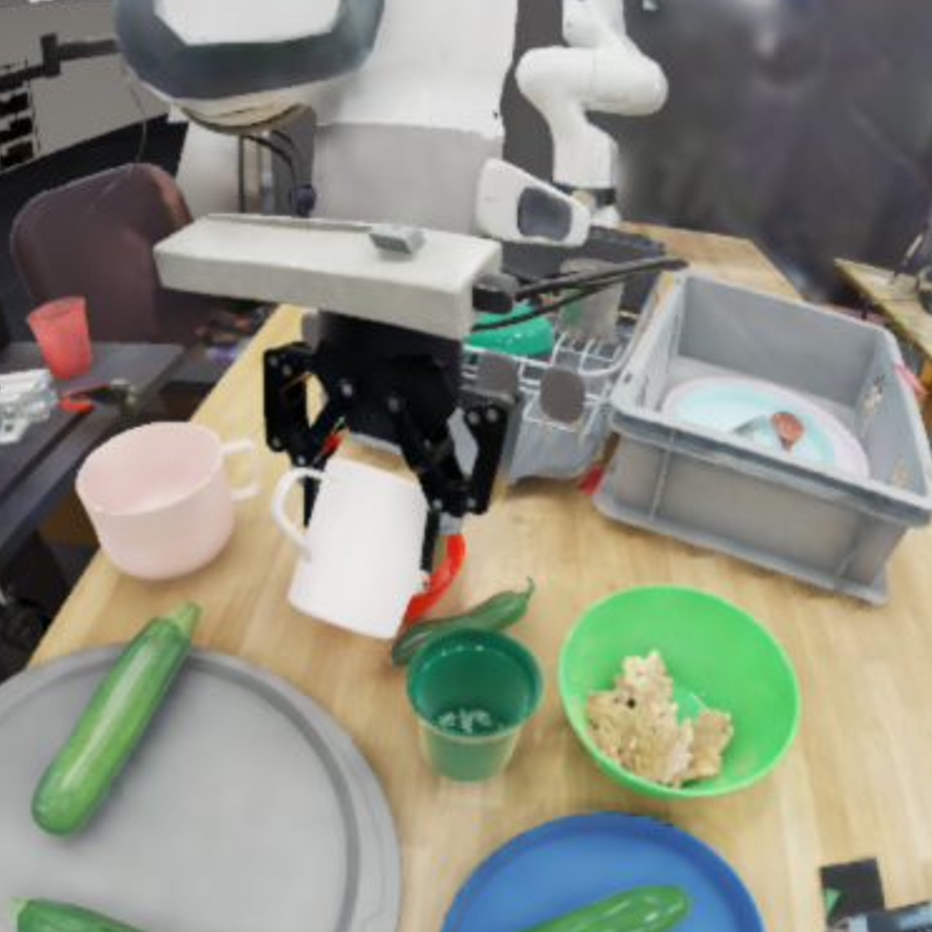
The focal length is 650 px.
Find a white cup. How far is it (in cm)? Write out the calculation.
Position in the image: (352, 541)
Endpoints: (318, 617), (369, 466)
Size in pixels = sqrt((369 - 318)^2 + (617 - 466)^2) = 159 px
Actual size: about 8.2 cm
Distance from the camera = focal length * actual size / size in pixels = 650 * 8.2 / 159 = 33.5 cm
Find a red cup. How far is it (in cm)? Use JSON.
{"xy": [71, 355], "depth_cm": 72.2}
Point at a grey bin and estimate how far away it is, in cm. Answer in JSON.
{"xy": [850, 511], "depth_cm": 45.7}
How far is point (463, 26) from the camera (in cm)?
21.7
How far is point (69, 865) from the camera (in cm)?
32.0
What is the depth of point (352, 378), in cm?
31.9
